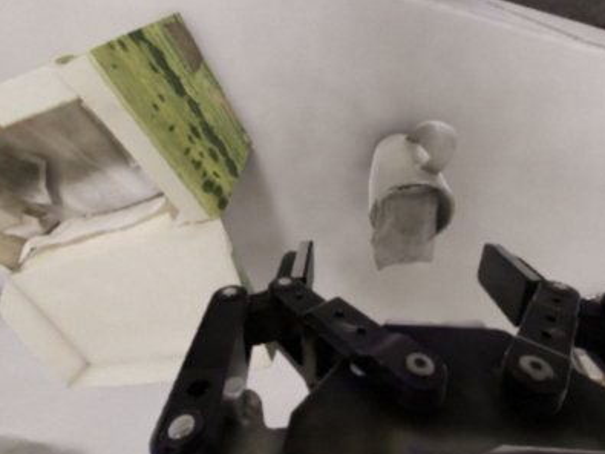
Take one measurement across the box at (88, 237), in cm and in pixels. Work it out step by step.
Actual size ≈ 27.9 cm
Edges: (6, 81), (164, 381)
Apparent size = sqrt((164 - 6)^2 + (381 - 81)^2) = 339 px
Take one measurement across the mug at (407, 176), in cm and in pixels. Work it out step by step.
Actual size ≈ 6.3 cm
Edges: (370, 175), (443, 178)
Apparent size = sqrt((443 - 370)^2 + (178 - 175)^2) = 73 px
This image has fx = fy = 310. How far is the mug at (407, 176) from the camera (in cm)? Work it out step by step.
Depth = focal length * actual size / apparent size = 310 * 6.3 / 73 = 26.8 cm
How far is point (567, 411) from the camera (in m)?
0.07
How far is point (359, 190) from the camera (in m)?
0.37
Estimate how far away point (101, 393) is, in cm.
48.8
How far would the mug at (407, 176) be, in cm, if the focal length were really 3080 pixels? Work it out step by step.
Depth = focal length * actual size / apparent size = 3080 * 6.3 / 73 = 265.8 cm
